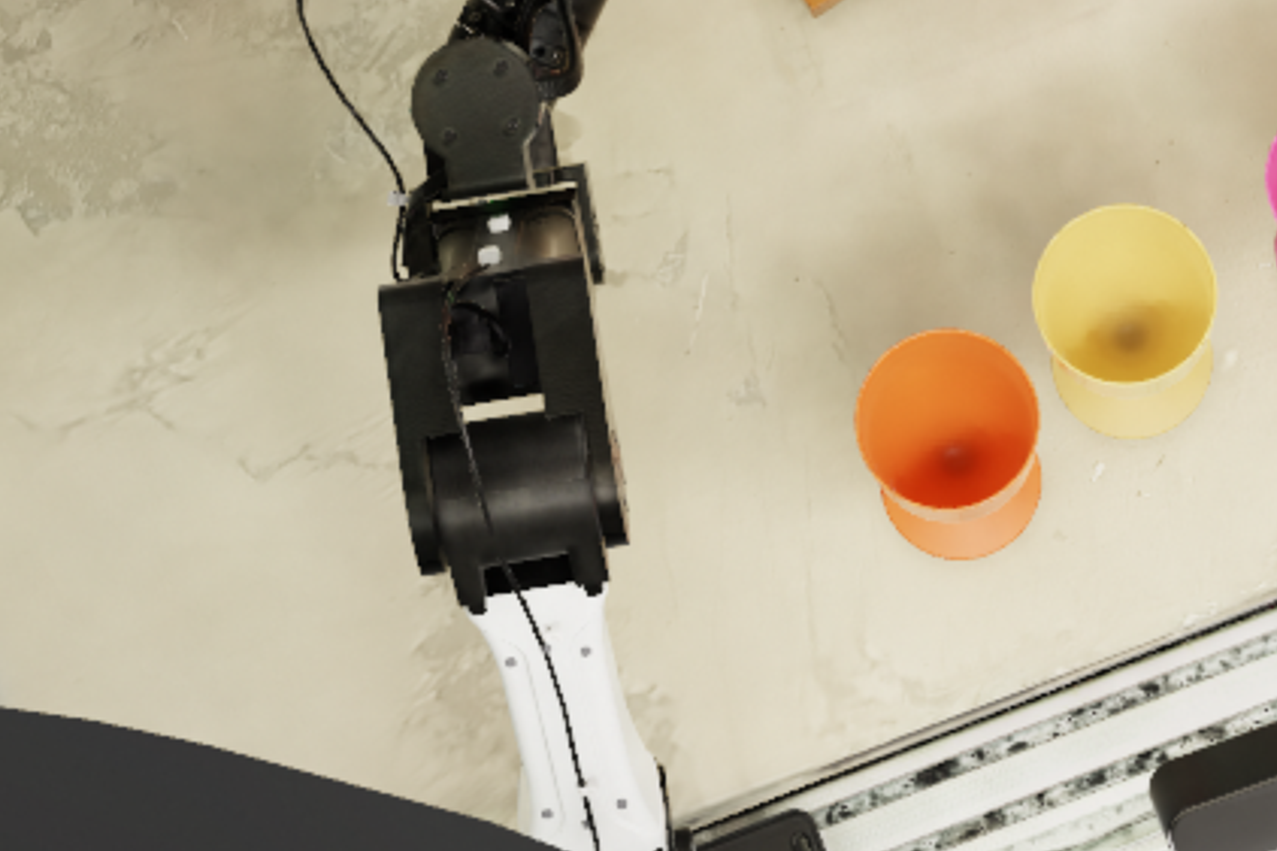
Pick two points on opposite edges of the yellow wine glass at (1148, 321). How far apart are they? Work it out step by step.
Real size ≈ 8.0 cm
Opposite edges: (1038, 321), (1213, 321)
Size in pixels = 1213 - 1038 = 175 px
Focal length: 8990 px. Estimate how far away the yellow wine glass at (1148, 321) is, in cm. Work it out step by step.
Distance from the camera = focal length × real size / size in pixels = 8990 × 8.0 / 175 = 411.0 cm
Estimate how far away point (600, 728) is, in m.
3.910
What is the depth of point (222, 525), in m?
4.191
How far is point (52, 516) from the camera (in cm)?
419.5
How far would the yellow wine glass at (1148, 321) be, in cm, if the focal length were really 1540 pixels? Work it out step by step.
Distance from the camera = focal length × real size / size in pixels = 1540 × 8.0 / 175 = 70.4 cm
